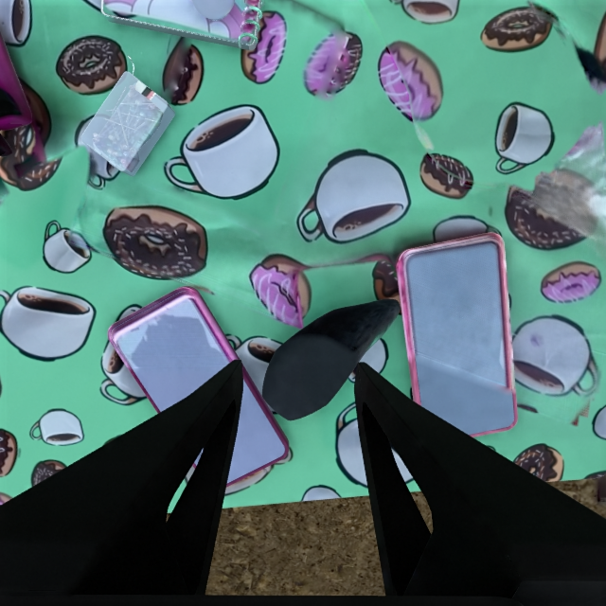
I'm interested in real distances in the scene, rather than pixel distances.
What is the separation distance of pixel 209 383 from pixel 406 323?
0.184 meters

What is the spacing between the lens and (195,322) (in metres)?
0.231

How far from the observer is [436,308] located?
0.231m

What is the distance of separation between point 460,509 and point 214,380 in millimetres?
67

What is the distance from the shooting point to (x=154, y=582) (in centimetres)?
5.0

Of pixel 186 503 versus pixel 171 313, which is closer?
pixel 186 503

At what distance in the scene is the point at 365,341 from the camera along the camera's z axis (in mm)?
212

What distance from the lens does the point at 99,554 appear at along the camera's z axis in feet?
0.118

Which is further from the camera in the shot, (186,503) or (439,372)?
(439,372)

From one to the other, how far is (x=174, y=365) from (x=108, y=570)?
0.699ft

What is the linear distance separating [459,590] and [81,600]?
52 millimetres

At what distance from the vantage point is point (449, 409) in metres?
0.244

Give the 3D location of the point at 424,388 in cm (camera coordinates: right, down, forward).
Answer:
(10.0, 7.0, 24.1)

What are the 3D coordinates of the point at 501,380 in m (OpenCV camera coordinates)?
(0.162, 0.063, 0.241)

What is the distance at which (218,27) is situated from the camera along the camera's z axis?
0.203 metres

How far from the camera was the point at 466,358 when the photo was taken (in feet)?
0.780

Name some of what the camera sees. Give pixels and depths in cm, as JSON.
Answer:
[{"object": "phone", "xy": [473, 366], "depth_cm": 23.9}]

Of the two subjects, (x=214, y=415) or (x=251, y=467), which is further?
(x=251, y=467)
